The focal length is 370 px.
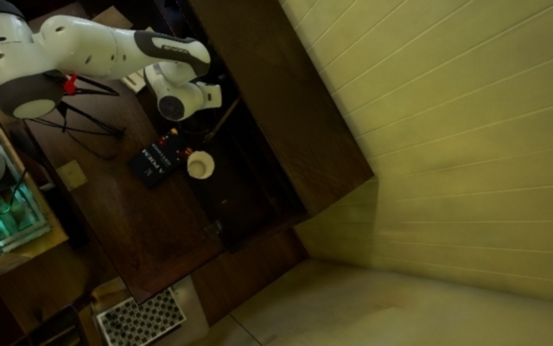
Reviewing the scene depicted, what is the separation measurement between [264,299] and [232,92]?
115.0 centimetres

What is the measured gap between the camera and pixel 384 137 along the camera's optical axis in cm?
114.7

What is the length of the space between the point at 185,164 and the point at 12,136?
1.04 meters

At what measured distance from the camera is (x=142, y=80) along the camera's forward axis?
124.1 cm

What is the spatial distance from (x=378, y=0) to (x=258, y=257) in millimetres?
1591

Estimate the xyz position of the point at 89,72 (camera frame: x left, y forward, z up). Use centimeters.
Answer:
(36.8, 73.2, 19.8)

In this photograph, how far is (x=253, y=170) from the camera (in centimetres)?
135.4

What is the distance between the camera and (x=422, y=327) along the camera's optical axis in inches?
43.32

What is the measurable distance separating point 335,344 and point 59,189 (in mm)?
1435

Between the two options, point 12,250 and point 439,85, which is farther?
point 12,250

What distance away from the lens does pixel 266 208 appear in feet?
4.46

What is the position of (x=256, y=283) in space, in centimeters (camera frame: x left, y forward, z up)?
(11.7, 213.9, -63.2)

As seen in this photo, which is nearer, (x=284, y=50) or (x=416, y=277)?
(x=284, y=50)

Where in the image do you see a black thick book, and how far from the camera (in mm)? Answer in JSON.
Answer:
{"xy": [168, 144], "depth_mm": 1236}

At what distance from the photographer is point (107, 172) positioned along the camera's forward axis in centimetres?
121.6

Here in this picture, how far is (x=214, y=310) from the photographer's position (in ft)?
6.69

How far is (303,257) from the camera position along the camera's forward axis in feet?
7.42

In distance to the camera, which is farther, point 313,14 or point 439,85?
point 313,14
